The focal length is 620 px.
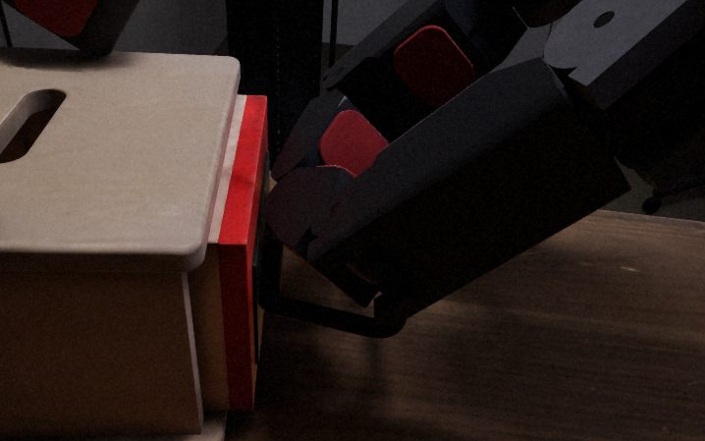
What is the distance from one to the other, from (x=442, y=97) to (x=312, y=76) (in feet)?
2.299

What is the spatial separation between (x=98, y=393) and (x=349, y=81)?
167 millimetres

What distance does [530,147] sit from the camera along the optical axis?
0.164 meters

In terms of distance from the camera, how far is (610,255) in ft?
1.241

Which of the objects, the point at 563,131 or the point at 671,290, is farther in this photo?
the point at 671,290

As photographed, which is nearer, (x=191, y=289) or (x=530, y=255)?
(x=191, y=289)

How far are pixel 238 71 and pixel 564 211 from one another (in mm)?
176

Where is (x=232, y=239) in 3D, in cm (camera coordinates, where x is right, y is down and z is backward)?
(-4.0, 0.6, -20.8)

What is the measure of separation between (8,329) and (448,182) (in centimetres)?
15.4

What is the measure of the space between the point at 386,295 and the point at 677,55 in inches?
4.36

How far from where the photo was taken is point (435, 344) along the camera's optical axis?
0.310 meters

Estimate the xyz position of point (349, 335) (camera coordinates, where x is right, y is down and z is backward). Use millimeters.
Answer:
(-2, 57, -311)

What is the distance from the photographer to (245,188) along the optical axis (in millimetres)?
233

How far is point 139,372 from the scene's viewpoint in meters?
0.225

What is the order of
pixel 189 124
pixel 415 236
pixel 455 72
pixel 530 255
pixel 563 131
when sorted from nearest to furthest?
pixel 563 131 → pixel 415 236 → pixel 189 124 → pixel 455 72 → pixel 530 255

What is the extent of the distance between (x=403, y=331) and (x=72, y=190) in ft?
0.575

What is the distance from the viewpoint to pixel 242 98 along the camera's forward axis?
293 millimetres

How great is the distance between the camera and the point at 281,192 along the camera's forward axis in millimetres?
250

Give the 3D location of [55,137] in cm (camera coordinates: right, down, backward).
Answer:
(-10.9, -3.0, -22.9)

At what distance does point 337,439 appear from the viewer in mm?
262

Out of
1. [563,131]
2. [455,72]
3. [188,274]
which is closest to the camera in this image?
[563,131]

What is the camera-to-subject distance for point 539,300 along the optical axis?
0.342 m

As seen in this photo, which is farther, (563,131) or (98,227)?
(98,227)
